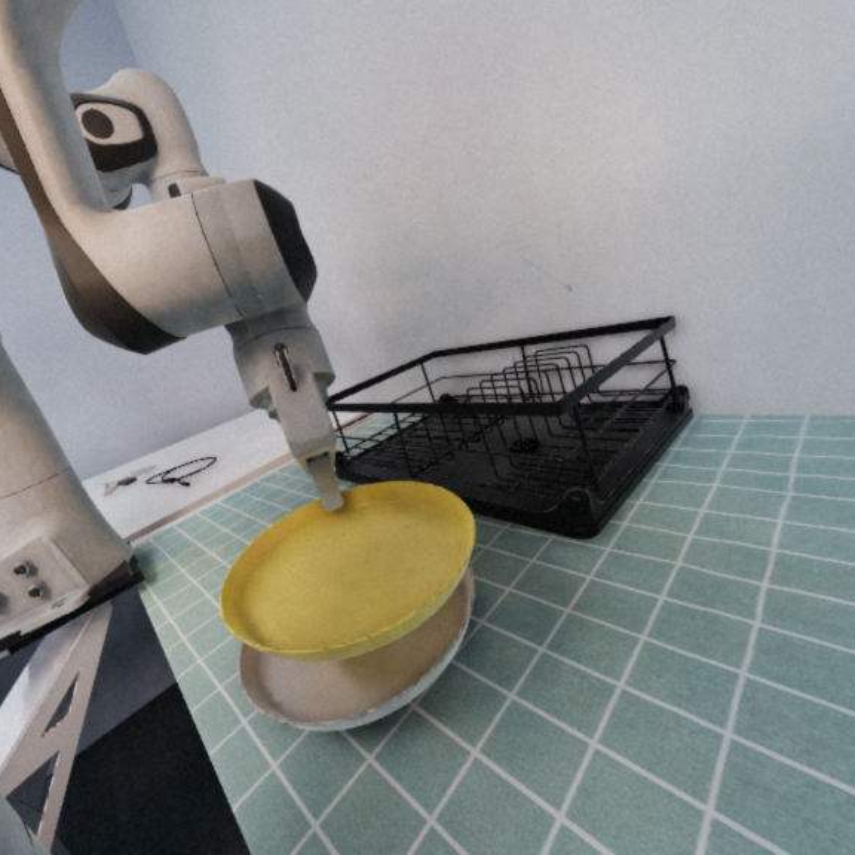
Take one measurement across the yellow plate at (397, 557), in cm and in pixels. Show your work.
Actual size ~ 18.1 cm
Opposite edges: (225, 626), (474, 519)
Size in the image = sqrt((474 - 225)**2 + (626 - 519)**2) = 271 px
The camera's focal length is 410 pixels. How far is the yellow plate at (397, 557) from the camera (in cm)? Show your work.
Distance from the camera = focal length * actual size / size in the image = 410 * 18.1 / 271 = 27.4 cm
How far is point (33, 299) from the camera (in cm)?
115.0
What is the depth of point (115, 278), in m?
0.28
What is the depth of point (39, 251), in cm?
115.4
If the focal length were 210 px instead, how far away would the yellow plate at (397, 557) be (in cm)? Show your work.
Distance from the camera = focal length * actual size / size in the image = 210 * 18.1 / 271 = 14.0 cm
